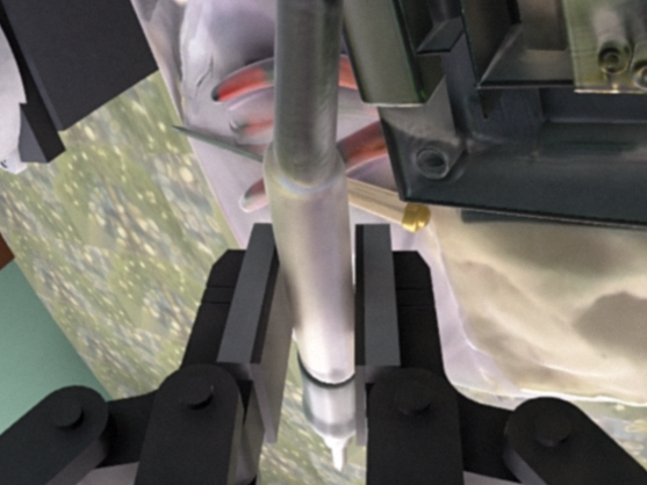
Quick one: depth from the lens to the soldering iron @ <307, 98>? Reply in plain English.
From the lens, the soldering iron @ <307, 98> is about 6.8 cm away.
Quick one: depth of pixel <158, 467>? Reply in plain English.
From the lens, pixel <158, 467> is about 7.2 cm away.
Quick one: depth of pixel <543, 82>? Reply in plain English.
From the lens, pixel <543, 82> is about 13.8 cm away.
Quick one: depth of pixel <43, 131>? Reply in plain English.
From the lens, pixel <43, 131> is about 37.8 cm away.
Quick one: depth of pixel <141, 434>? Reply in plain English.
From the lens, pixel <141, 434> is about 8.2 cm away.
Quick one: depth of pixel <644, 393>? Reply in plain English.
From the lens, pixel <644, 393> is about 24.2 cm away.
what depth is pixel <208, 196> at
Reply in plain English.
Pixel <208, 196> sits 135.8 cm from the camera.
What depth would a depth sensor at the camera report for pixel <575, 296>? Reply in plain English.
Looking through the camera, pixel <575, 296> is about 21.1 cm away.
